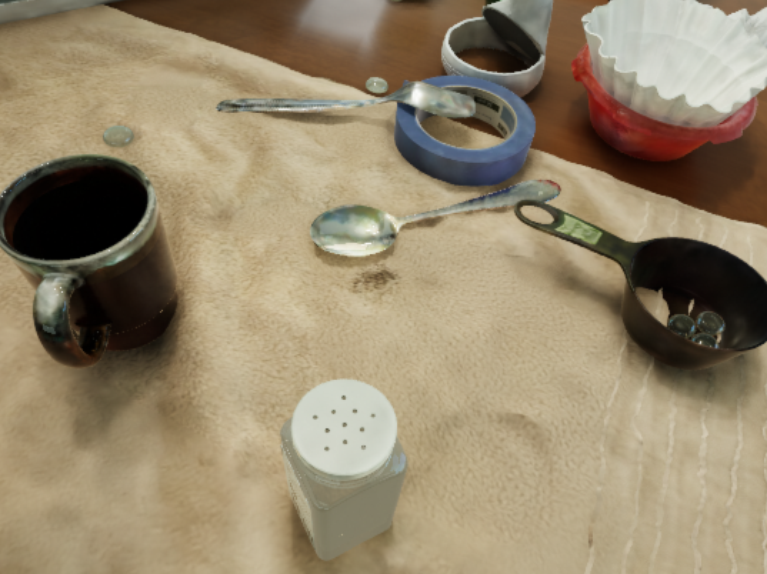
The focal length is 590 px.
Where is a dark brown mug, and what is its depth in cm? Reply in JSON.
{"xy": [112, 214], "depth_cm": 33.2}
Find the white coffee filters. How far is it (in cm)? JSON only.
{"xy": [713, 76], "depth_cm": 48.7}
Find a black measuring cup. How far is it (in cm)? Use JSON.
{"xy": [707, 273], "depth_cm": 38.3}
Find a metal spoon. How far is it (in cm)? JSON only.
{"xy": [422, 92], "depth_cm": 44.4}
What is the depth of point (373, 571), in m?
0.28
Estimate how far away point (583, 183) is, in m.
0.45
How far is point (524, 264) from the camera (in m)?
0.40
